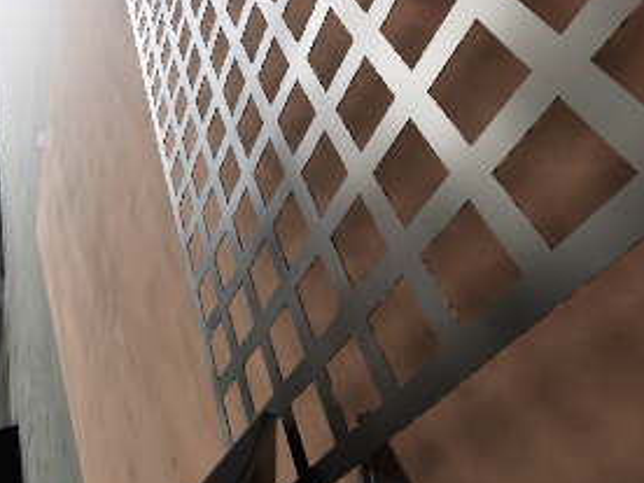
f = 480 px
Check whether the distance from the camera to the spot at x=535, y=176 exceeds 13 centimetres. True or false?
false
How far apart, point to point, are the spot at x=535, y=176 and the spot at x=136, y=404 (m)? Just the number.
0.213
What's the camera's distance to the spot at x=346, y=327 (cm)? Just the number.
6.9
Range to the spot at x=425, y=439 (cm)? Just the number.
8.7
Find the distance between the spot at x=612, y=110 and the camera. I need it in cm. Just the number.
3.6
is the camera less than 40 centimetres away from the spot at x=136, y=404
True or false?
true
